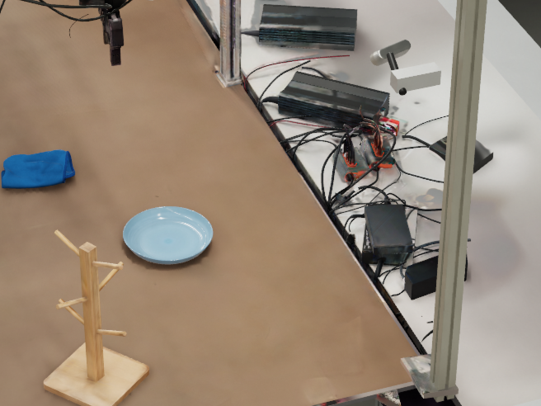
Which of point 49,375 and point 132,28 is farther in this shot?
point 132,28

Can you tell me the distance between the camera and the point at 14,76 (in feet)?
16.547

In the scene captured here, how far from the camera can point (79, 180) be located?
4.691 m

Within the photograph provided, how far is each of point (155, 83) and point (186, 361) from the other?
1045mm

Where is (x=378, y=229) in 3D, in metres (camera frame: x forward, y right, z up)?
(4.468, 0.234, -0.058)

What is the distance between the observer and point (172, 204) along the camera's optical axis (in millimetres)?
4620

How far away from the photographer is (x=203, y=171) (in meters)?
4.725

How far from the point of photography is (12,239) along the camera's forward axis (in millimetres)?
4507

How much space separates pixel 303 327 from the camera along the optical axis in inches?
168.28

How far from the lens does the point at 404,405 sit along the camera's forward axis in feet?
13.927

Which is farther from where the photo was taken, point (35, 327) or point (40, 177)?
point (40, 177)

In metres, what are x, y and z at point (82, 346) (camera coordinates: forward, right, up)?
(4.198, -0.386, -0.293)

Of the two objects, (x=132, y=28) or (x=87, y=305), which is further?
(x=132, y=28)

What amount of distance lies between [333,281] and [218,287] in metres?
0.246

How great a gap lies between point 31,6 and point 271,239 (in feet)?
3.846

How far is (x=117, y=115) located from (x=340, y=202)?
62.7 cm

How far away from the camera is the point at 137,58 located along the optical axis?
511.6cm
